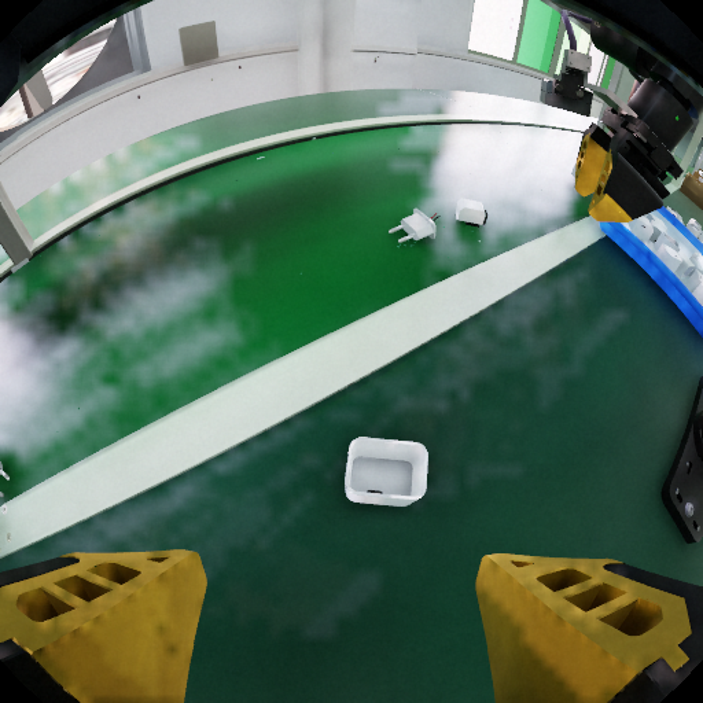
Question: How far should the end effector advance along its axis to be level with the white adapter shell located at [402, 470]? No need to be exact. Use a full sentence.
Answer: Depth-wise, along the approach, the white adapter shell located at [402, 470] lies in front of the fingers by 0.10 m.

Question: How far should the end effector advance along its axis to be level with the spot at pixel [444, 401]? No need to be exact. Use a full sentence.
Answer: Depth-wise, along the approach, the spot at pixel [444, 401] lies in front of the fingers by 0.13 m.

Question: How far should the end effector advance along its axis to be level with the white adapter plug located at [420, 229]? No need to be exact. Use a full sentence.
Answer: Depth-wise, along the approach, the white adapter plug located at [420, 229] lies in front of the fingers by 0.24 m.

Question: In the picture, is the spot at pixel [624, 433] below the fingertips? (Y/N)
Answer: N.

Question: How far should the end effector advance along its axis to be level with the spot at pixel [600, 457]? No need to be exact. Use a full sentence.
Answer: Depth-wise, along the approach, the spot at pixel [600, 457] lies in front of the fingers by 0.10 m.

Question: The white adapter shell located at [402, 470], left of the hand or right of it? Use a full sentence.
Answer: Relative to my fingers, the white adapter shell located at [402, 470] is on my right.

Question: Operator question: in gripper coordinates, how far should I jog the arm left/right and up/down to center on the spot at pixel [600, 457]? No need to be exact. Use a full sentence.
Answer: To center the spot at pixel [600, 457] on the tool axis, the gripper moves 0.18 m right and 0.03 m down.

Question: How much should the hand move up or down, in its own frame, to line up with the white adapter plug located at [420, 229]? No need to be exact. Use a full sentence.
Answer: The gripper's vertical error to the white adapter plug located at [420, 229], expressed in its own frame, is 0.15 m up.

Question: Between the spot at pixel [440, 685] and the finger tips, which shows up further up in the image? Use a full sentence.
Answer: In the image, the finger tips appear further up.

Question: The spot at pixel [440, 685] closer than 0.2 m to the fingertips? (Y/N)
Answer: Y

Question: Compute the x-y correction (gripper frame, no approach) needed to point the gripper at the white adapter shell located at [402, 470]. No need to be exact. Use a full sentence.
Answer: The sideways and vertical offset from the gripper's axis to the white adapter shell located at [402, 470] is 0.03 m right and 0.02 m down.

